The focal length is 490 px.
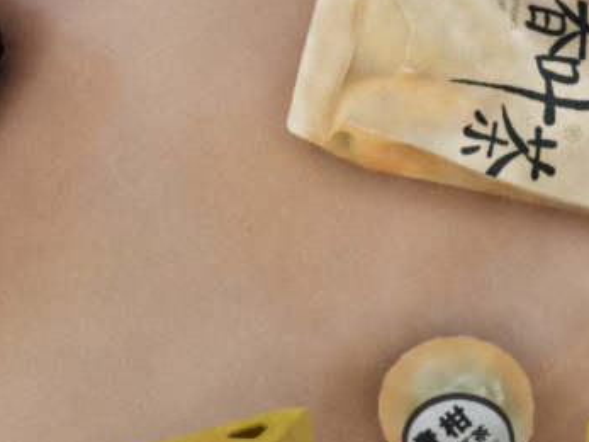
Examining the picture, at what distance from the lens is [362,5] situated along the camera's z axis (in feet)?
0.44

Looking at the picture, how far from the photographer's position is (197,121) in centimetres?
16.3

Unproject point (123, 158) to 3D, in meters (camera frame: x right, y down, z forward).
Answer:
(-0.048, -0.018, 0.169)

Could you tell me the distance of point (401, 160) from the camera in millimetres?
134

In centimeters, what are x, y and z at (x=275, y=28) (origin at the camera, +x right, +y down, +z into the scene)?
(-0.3, -5.8, 16.0)

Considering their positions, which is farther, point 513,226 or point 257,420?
point 513,226

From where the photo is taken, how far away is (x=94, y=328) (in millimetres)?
163

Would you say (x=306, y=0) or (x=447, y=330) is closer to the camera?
(x=447, y=330)

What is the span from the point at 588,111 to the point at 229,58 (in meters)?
0.11

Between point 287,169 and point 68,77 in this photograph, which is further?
point 68,77

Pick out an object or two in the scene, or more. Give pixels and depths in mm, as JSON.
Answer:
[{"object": "small wrapped ball", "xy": [482, 403], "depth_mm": 94}]

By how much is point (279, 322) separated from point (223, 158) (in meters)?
0.05

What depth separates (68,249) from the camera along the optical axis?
17.0cm

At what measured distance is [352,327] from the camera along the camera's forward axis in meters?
0.14

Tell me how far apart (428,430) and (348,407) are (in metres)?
0.04

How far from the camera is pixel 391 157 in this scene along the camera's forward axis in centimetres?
13.4

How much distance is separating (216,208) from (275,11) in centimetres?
6.3

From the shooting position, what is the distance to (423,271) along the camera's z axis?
0.13 meters
